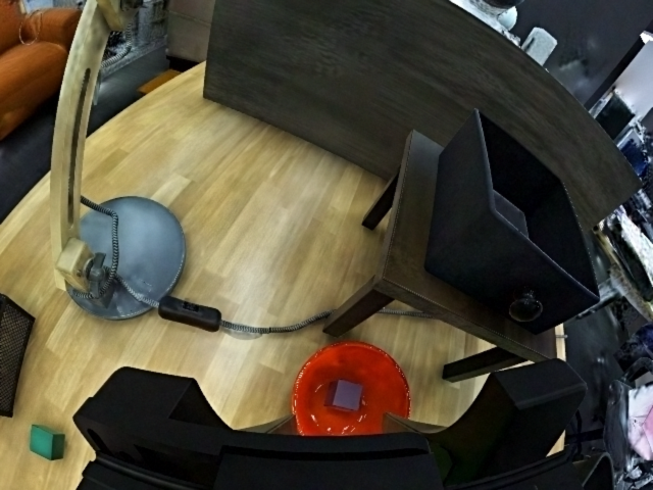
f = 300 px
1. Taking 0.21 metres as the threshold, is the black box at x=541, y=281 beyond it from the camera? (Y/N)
N
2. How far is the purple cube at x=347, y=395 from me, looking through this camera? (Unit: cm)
24.3
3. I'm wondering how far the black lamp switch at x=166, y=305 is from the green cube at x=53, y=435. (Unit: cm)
17.0
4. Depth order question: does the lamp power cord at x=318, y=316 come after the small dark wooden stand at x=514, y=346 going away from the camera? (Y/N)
Y
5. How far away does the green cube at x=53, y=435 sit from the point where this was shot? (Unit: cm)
13.3
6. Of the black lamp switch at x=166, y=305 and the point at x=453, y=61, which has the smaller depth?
black lamp switch at x=166, y=305
